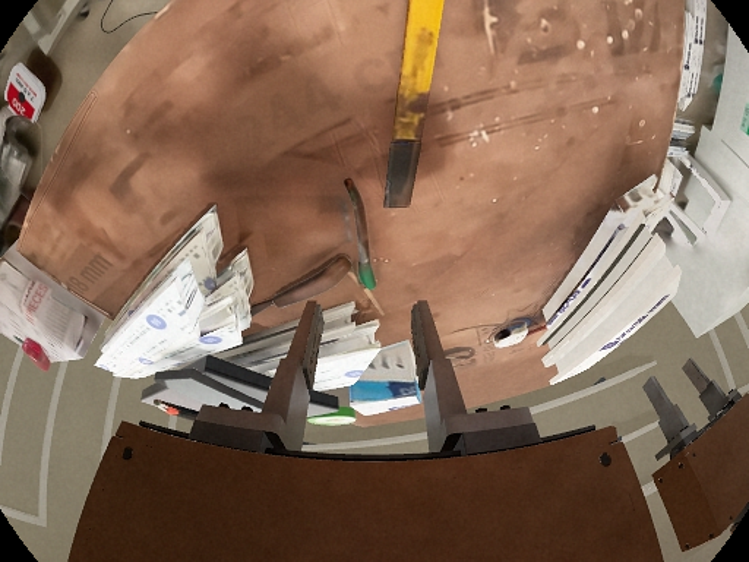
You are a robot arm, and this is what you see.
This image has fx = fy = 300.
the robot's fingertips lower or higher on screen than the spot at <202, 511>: higher
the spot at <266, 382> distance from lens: 341 mm
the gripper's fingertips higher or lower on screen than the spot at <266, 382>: higher
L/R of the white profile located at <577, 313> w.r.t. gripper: right
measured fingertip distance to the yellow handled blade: 134 mm
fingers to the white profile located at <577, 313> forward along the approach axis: 152 mm
